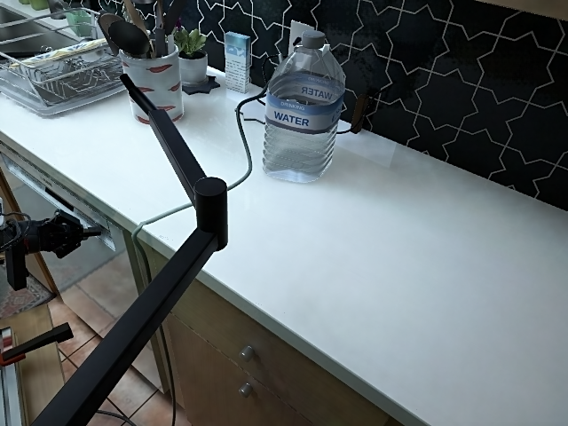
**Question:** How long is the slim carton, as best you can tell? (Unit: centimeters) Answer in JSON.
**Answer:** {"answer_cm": 16.6}

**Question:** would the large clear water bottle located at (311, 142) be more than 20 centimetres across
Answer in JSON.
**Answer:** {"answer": false}

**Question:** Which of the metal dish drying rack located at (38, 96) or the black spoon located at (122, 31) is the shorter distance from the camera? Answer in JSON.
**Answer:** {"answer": "black spoon"}

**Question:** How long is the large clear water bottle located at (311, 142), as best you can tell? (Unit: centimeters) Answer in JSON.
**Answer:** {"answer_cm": 27.7}

